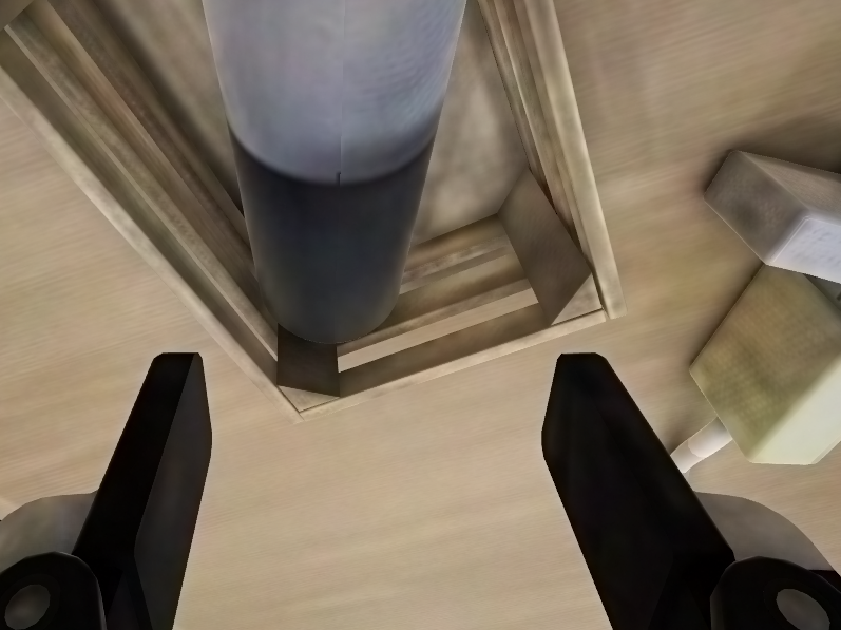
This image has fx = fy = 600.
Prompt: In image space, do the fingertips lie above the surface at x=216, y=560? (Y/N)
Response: Y

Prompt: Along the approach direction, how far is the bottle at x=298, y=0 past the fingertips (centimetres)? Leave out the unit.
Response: 1.0

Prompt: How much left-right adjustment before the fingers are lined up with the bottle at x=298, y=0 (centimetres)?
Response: left 1.2

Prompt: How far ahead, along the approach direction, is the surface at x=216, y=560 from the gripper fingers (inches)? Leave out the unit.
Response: 6.4

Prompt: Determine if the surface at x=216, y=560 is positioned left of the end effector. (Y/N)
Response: Y

